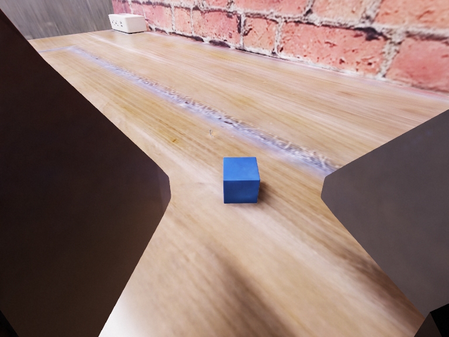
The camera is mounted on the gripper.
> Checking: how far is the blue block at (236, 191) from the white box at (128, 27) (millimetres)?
about 803 mm
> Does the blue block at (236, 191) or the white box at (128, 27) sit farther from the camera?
the white box
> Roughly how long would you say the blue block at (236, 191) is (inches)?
about 1.4 in
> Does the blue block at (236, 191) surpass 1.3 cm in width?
yes
